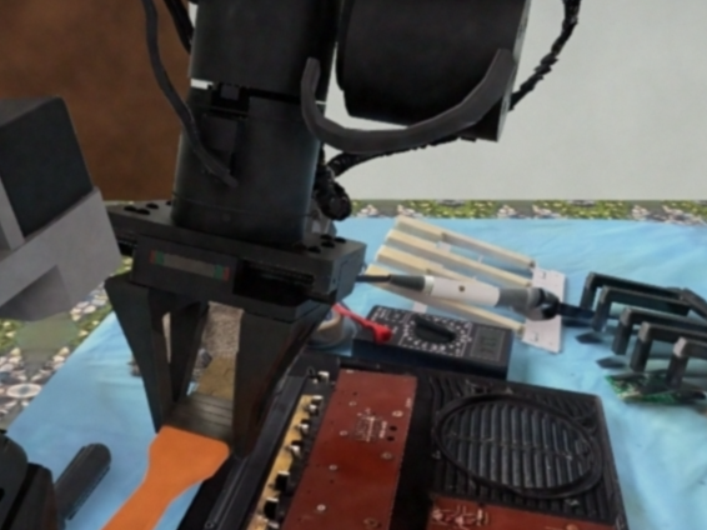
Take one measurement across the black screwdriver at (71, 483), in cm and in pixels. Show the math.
Actual size ≈ 2.0 cm
Opposite edges: (60, 475), (89, 496)
Size in the image = √((89 − 60)² + (496 − 475)²) = 36 px
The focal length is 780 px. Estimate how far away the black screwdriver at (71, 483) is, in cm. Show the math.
Distance from the camera = focal length × actual size ÷ size in the image = 780 × 2.0 ÷ 36 = 43.3 cm
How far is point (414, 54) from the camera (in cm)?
27.2
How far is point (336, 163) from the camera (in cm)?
41.0
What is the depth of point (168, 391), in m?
0.346
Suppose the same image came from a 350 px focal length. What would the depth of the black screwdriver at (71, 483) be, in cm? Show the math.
Distance from the camera = focal length × actual size ÷ size in the image = 350 × 2.0 ÷ 36 = 19.4 cm
